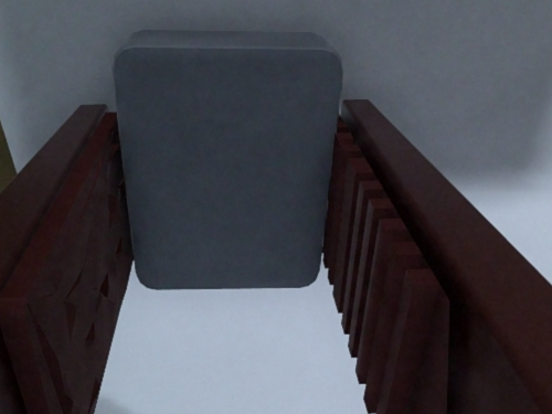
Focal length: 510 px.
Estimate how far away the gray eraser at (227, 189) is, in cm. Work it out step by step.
Real size ≈ 3.6 cm
Edges: (227, 31), (227, 289)
Size in the image = 289 - 31 = 258 px
Depth = focal length * real size / size in the image = 510 * 3.6 / 258 = 7.1 cm
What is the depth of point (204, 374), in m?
0.133
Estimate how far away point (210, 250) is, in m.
0.074
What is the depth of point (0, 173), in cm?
10.3
